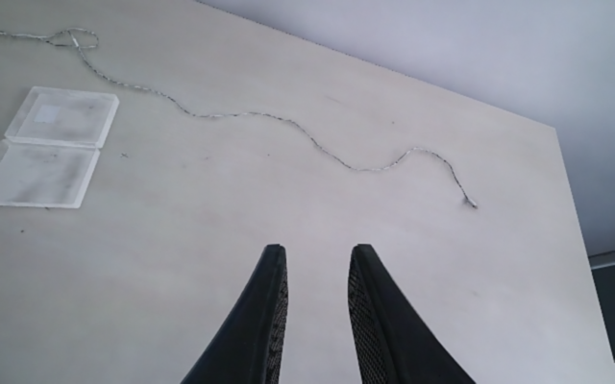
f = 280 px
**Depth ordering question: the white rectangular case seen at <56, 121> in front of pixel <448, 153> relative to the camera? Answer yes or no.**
Yes

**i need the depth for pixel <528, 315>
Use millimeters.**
Somewhere near 378 mm.

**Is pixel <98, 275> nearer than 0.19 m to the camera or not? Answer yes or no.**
No

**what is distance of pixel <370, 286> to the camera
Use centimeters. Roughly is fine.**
It's about 7 cm away.

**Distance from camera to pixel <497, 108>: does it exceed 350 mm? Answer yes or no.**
Yes

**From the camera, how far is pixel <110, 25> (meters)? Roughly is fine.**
0.49 m or so.

